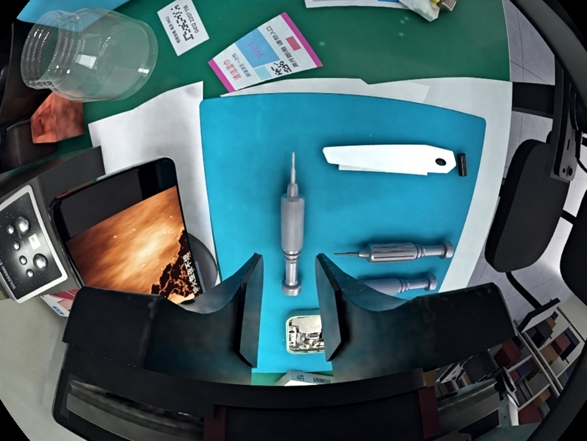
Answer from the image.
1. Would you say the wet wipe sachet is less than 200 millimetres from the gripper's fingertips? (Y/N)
Y
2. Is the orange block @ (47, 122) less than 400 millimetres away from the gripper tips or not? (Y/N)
Y
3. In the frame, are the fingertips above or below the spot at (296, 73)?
below
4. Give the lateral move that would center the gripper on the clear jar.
left 88 millimetres
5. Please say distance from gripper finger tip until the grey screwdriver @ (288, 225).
25 millimetres
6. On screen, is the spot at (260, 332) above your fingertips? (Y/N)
N
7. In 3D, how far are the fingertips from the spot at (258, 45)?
133 millimetres
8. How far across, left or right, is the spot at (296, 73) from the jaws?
right 7 millimetres
